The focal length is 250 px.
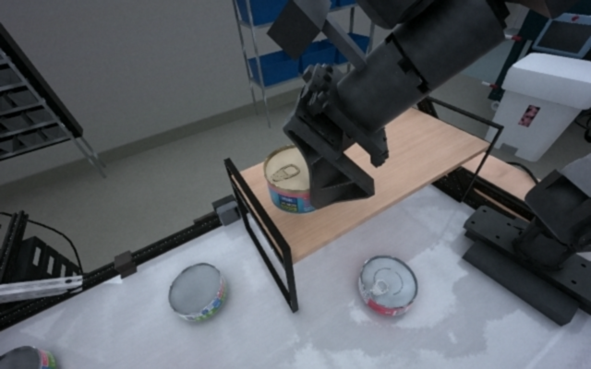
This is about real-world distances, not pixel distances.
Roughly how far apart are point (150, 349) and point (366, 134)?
0.436 metres

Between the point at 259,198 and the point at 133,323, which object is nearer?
the point at 259,198

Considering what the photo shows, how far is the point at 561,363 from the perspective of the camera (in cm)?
32.8

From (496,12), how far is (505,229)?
406 millimetres

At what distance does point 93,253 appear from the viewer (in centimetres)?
151.1

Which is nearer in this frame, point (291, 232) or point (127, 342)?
point (291, 232)

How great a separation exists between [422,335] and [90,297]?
55.2cm

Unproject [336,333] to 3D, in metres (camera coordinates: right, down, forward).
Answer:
(0.061, 0.222, 0.373)

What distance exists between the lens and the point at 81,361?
37.5cm

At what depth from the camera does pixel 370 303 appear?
38.3 centimetres

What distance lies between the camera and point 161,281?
455 millimetres

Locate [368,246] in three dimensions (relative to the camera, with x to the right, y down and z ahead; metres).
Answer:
(0.138, 0.117, 0.472)

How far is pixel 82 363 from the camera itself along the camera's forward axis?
1.224 ft

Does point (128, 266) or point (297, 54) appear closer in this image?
point (297, 54)

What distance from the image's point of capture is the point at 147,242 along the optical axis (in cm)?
154.0

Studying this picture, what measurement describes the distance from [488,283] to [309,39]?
46.5cm

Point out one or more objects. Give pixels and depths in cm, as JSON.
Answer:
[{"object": "can", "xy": [381, 307], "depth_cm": 36.9}]

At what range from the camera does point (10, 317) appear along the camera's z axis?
0.411m
